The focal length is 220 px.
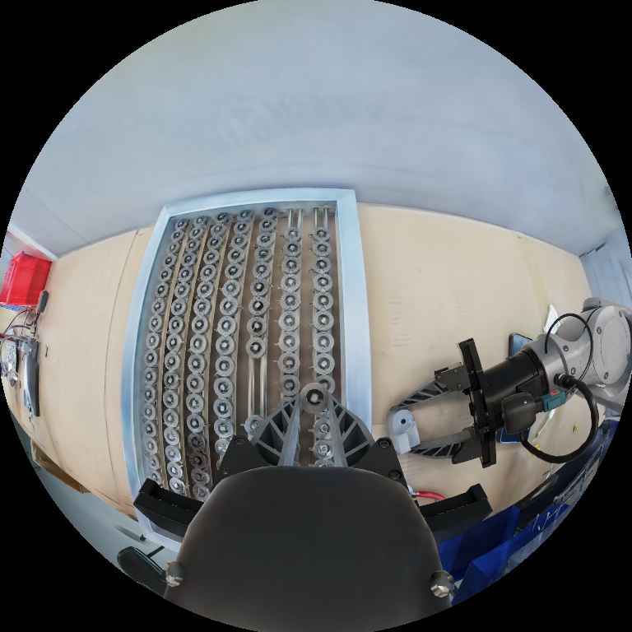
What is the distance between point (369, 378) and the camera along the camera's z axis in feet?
0.652

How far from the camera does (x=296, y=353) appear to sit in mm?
222

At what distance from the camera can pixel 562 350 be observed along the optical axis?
108 mm

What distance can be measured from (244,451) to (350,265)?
0.201m

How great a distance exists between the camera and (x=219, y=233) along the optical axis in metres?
0.256

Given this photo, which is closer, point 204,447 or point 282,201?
point 204,447

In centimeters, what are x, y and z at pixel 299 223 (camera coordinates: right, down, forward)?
(-2.1, -11.9, 26.8)

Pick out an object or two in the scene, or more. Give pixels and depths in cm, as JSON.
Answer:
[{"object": "steel tray", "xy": [360, 397], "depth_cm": 19.4}, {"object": "grey spiral spring", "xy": [316, 397], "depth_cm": 14.3}]

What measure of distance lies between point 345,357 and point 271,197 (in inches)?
8.64

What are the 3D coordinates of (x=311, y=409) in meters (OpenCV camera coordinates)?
(-0.003, 0.063, 0.141)

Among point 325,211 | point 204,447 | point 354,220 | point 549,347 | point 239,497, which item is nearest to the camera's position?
point 239,497

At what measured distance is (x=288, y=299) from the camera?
23.0cm

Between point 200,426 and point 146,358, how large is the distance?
106mm

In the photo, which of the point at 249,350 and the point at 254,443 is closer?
the point at 254,443

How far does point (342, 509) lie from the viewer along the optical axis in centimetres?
1.5

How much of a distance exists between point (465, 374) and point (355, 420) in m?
0.133

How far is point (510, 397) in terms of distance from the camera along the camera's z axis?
117mm

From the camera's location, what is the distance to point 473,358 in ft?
0.557
